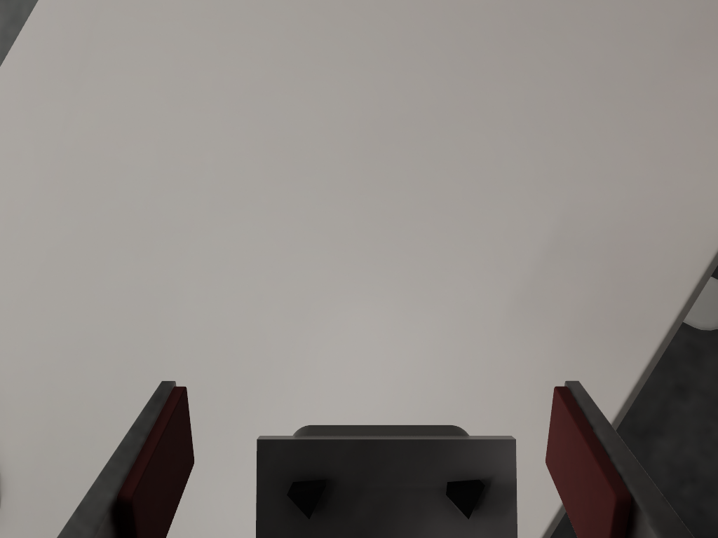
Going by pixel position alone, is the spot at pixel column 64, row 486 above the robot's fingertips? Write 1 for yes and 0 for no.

0

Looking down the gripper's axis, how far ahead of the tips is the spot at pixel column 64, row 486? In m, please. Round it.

0.27

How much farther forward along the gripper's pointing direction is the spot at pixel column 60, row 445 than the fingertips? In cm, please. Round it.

29

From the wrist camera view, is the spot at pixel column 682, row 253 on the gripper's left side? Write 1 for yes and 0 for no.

0

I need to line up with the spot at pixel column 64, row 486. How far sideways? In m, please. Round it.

left by 0.23

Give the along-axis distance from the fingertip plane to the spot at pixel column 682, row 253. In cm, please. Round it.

17

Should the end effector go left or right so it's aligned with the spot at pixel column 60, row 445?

left

